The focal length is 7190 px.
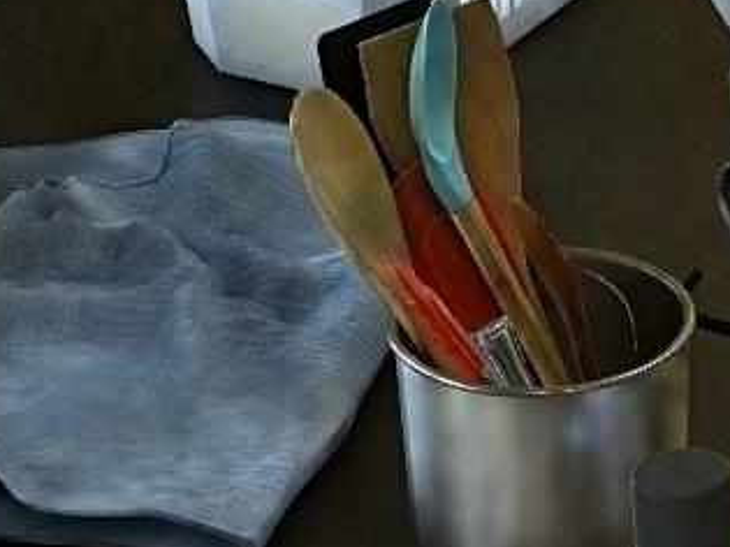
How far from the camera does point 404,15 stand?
3394 mm

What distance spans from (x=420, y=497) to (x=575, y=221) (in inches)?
17.71

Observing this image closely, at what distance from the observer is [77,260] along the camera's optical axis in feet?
12.291

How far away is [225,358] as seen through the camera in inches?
143.58

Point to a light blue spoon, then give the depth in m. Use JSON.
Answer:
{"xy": [499, 274], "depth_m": 3.368}

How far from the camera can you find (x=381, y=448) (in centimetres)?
358.6

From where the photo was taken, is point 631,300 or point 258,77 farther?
point 258,77

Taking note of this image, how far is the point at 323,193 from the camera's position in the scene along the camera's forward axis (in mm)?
3312

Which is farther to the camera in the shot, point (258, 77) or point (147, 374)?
point (258, 77)

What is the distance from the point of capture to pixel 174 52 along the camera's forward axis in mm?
3999

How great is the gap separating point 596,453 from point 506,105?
19.6 cm

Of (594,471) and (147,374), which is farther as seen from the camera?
(147,374)

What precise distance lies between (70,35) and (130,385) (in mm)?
435

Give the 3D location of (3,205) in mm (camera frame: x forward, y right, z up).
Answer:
(3771, -189, 36)

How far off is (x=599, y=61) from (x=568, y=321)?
619 mm

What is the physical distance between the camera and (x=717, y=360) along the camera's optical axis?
3.647 metres

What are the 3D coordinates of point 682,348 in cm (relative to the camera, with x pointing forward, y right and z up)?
(334.1, 14.7, -3.5)

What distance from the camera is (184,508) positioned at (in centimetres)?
349.1
